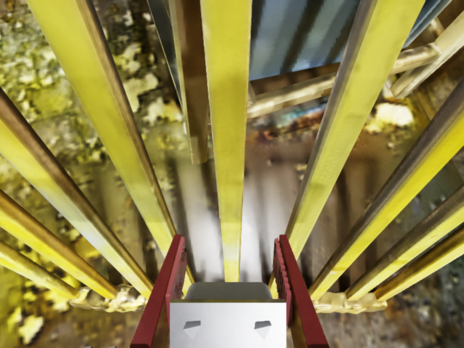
| finger-to-yellow slatted rack near 440,223 gap | 17.5 cm |
| the point at 348,28 left-right relation to gripper | right |
| Cam view up-or-down from the gripper's centerline for the point at 399,58 | up |
| gripper tip distance to the point at 161,32 | 36.1 cm |
| sideways move to the point at 399,58 | right: 24.0 cm |
| the point at 348,28 vert. offset from the gripper's centerline, wrist cam | up: 12.8 cm |
